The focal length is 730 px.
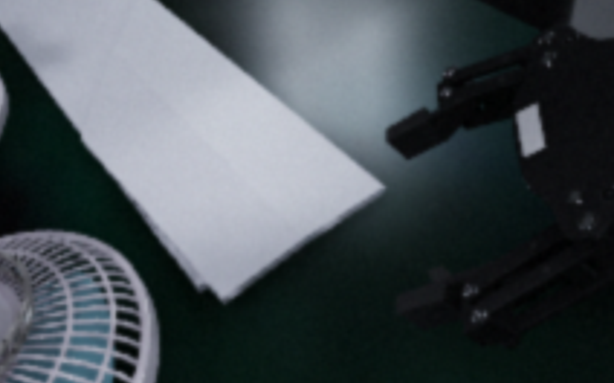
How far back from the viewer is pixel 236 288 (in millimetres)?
402

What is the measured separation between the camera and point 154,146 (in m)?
0.484

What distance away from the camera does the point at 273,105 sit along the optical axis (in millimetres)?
508

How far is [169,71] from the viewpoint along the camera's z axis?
21.28 inches

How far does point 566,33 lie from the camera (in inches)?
10.63

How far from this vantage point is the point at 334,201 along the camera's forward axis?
44.2 cm

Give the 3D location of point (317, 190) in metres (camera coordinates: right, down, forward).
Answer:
(0.004, -0.001, 0.449)

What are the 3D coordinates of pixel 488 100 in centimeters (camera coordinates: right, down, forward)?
(6.5, -3.4, 29.2)

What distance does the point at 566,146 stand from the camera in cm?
24.4

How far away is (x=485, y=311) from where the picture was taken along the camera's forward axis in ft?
0.786

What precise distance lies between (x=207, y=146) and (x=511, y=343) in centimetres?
27.8
